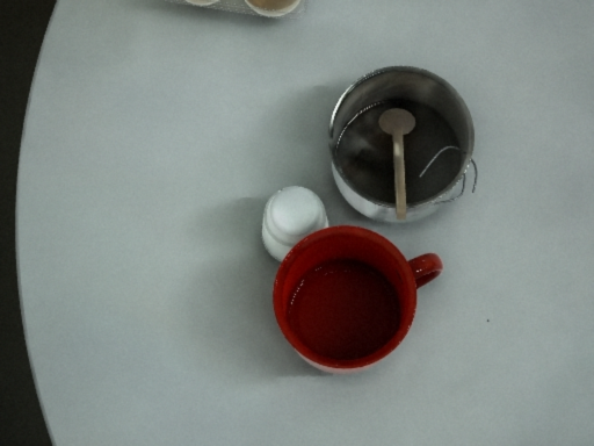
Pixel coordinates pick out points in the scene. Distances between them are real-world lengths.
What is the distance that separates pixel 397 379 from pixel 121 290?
0.638 ft

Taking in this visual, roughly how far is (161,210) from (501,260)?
232 millimetres

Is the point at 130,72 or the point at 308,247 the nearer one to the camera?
the point at 308,247

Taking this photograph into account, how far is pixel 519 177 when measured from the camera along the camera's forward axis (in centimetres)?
133.9

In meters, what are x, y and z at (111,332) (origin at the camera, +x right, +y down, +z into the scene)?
(-0.124, 0.073, 1.320)

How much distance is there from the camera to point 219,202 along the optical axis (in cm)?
133.7

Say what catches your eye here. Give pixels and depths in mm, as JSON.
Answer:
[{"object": "red mug", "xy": [320, 283], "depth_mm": 1323}, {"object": "spoon", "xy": [401, 124], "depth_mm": 1324}]

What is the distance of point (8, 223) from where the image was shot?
6.916 ft

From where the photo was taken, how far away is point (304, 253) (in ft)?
4.138

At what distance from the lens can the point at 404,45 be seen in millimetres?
1358

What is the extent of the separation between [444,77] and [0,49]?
0.904 metres

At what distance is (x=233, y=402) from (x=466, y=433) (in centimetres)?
15.6

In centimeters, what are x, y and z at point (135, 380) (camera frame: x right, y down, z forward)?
(-10.8, 10.5, 131.4)

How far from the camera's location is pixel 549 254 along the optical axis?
1328mm

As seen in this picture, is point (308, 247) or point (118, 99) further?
point (118, 99)

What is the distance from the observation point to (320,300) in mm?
1321

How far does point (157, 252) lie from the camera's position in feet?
4.366
